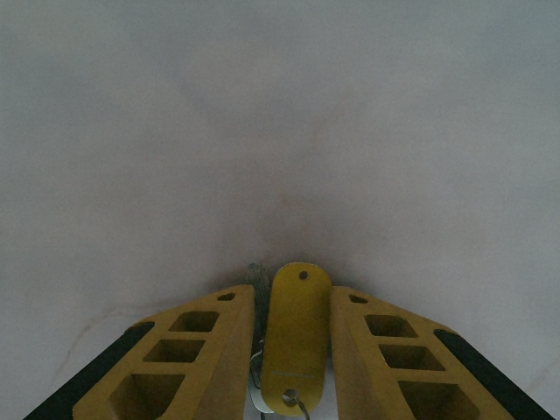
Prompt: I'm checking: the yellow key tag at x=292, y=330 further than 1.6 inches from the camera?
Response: Yes.

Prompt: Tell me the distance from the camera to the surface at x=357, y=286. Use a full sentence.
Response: From the viewpoint of this photo, the surface at x=357, y=286 is 3.8 inches away.

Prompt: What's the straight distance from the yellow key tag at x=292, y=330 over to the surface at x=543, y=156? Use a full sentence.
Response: From the yellow key tag at x=292, y=330 to the surface at x=543, y=156 it is 4.3 inches.

